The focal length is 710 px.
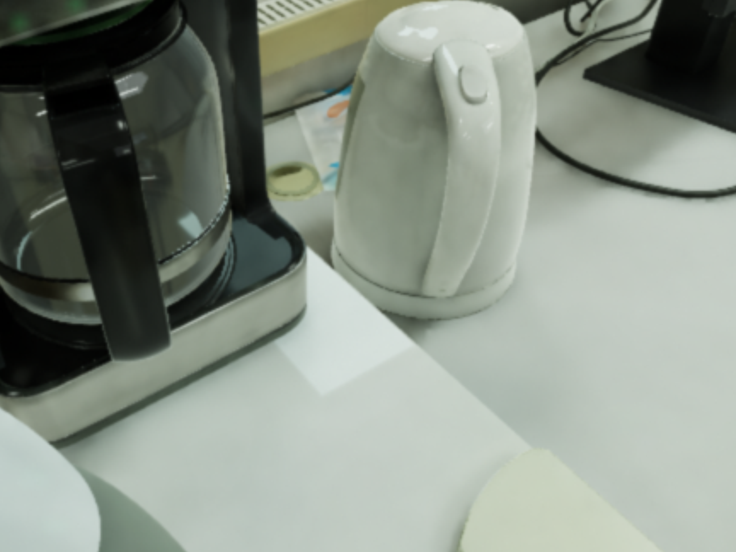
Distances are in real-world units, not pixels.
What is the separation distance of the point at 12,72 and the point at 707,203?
67.9 centimetres

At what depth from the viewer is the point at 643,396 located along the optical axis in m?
0.598

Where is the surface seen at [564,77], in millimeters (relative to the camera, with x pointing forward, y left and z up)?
(955, -227, 250)

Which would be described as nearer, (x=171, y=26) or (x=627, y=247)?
(x=171, y=26)

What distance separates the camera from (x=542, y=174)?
0.800 meters

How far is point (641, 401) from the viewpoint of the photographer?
23.38 inches

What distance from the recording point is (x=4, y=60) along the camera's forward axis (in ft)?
0.876

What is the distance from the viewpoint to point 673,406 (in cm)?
59.3

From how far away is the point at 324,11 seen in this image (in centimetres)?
77.3

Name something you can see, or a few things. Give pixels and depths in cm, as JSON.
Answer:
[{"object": "white electric kettle", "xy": [430, 75], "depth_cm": 50.7}]

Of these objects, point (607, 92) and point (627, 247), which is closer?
point (627, 247)

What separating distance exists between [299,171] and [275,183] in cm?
4.5

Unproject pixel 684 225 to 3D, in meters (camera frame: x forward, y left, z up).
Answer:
(0.748, -0.274, 0.050)

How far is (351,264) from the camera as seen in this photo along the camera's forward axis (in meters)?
0.637

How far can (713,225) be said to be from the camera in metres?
0.750

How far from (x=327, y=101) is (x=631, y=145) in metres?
0.330

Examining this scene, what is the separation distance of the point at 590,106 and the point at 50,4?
2.524 ft
